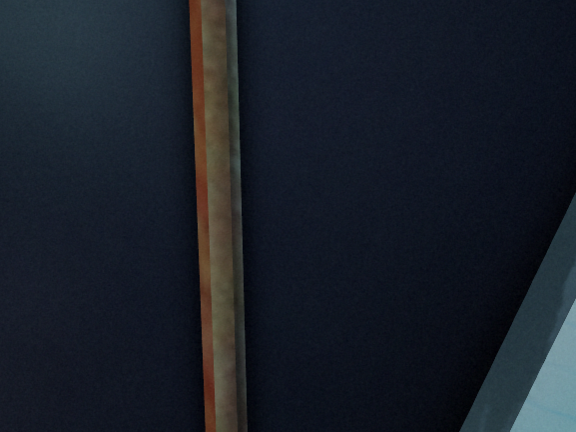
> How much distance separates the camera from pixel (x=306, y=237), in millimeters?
132 millimeters
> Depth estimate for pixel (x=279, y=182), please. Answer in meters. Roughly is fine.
0.13 meters
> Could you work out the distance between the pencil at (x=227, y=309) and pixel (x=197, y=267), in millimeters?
11 millimeters
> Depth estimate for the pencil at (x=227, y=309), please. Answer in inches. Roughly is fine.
5 inches
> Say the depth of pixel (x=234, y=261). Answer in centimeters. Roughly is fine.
12 centimeters
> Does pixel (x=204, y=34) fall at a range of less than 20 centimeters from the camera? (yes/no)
Yes
